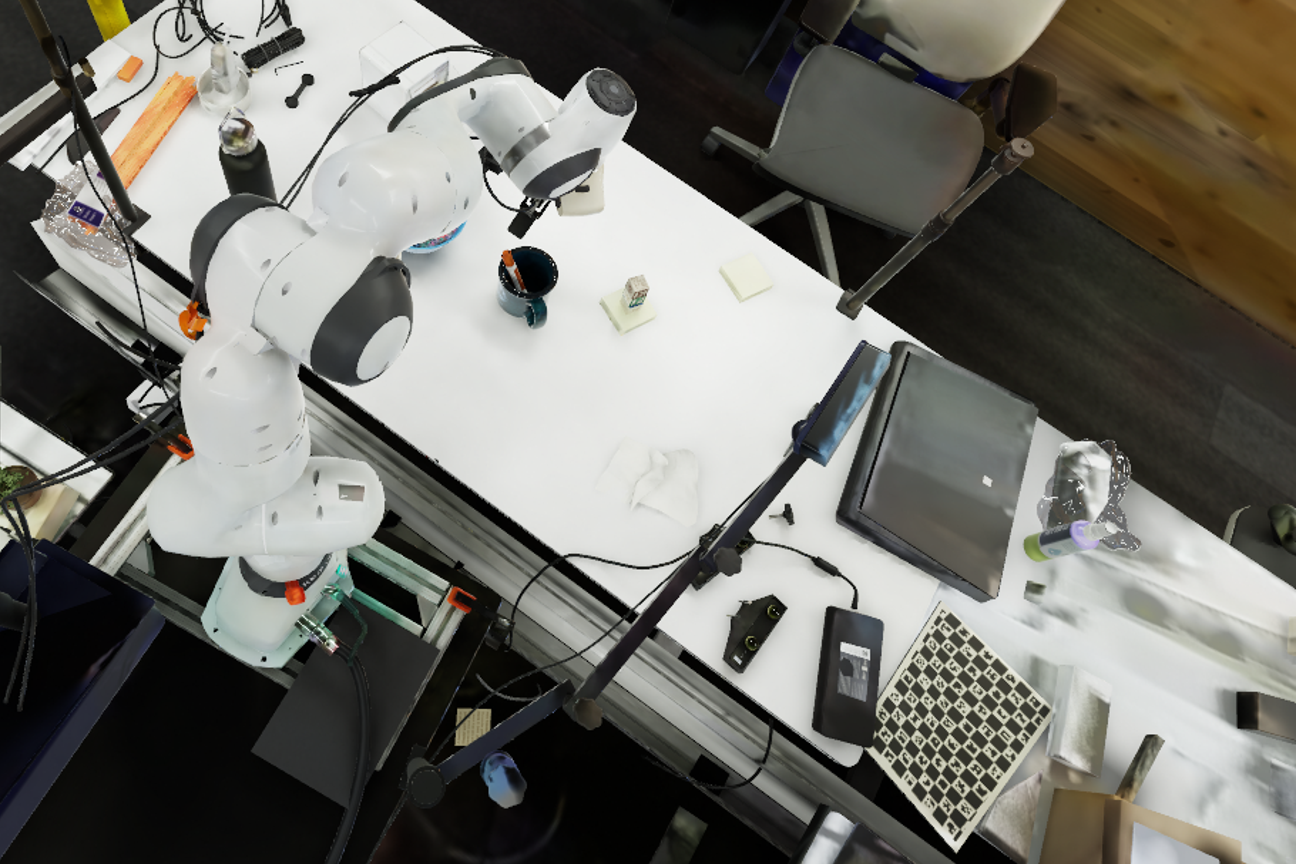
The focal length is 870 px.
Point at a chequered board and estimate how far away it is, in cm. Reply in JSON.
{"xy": [942, 733], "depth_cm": 139.5}
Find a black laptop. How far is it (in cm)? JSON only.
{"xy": [930, 467], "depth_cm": 156.1}
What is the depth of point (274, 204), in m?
0.800
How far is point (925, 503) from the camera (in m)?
1.531
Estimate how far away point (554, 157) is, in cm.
102.9
